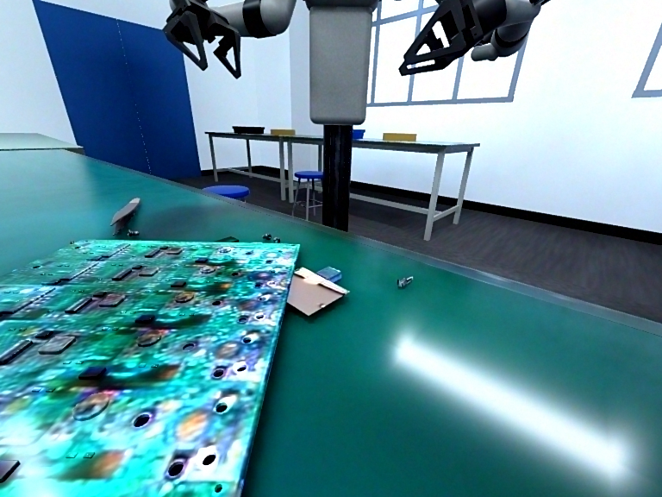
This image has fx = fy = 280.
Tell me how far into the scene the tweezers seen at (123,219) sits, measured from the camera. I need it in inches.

9.6

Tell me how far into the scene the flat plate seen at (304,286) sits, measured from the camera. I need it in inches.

5.6

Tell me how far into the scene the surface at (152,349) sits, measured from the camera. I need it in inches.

3.9

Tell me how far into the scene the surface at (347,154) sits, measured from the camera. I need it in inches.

38.2

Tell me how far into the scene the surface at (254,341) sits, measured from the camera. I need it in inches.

4.1

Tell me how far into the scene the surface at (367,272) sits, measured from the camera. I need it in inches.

6.7

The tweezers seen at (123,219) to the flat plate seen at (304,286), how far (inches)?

7.9

